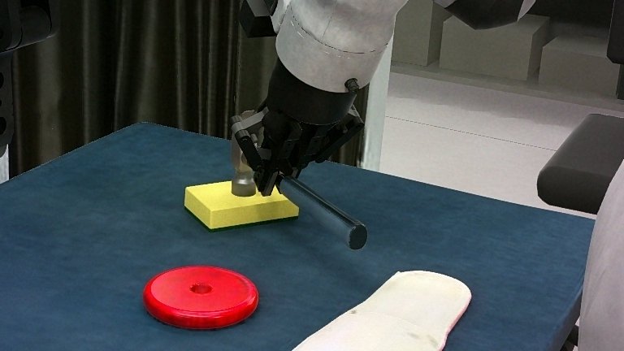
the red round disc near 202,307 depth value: 93.8 cm
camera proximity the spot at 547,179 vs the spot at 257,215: the spot at 257,215
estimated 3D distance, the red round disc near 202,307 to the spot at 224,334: 2.9 cm
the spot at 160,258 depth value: 105.7 cm
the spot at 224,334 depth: 93.0 cm
